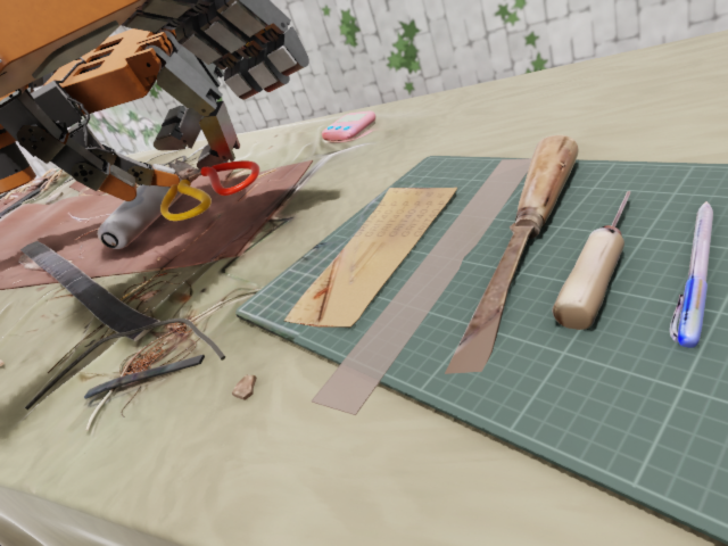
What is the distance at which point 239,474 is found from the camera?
12.31 inches

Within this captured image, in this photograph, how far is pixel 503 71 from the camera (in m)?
0.784

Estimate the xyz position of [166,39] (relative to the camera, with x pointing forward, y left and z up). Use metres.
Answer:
(0.556, 0.213, 0.253)

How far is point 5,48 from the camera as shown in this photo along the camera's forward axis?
1.027 feet

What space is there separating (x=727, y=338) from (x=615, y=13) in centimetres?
58.1

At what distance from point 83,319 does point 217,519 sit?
0.364 metres

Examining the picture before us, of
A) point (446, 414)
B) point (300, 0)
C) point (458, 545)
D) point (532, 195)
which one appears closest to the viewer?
point (458, 545)

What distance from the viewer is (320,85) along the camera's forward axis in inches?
35.96

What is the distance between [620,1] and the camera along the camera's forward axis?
67.7cm

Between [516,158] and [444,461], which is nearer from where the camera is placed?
[444,461]

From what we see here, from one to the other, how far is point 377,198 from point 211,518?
0.357 meters

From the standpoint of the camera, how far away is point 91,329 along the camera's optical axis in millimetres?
534

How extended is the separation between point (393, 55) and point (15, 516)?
767 mm

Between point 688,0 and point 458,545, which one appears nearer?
point 458,545

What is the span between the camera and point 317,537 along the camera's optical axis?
26.2 centimetres

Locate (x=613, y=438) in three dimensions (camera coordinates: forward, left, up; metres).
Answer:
(0.247, -0.120, -0.080)

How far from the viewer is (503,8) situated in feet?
2.401
